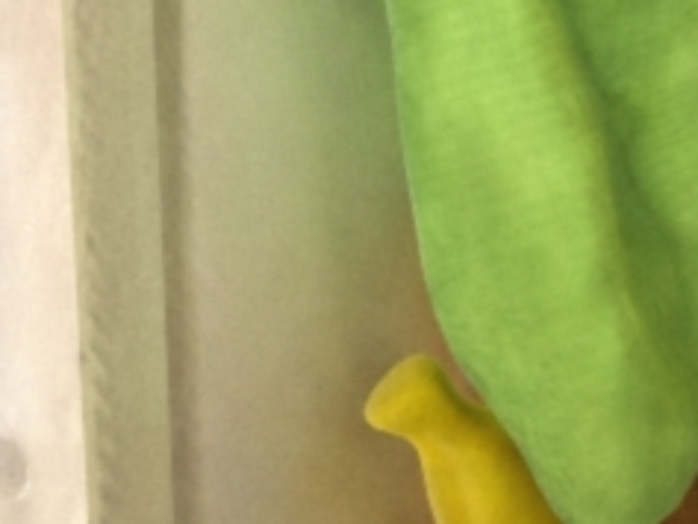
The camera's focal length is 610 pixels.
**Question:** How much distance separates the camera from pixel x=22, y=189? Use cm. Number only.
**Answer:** 9.3

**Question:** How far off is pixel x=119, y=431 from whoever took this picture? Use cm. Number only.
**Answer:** 9.3

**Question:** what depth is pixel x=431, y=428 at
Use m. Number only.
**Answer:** 0.103

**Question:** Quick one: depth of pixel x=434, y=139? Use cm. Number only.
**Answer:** 8.8

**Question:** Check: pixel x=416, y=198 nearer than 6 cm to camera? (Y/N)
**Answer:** N

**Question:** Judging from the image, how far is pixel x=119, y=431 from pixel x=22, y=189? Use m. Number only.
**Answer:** 0.034

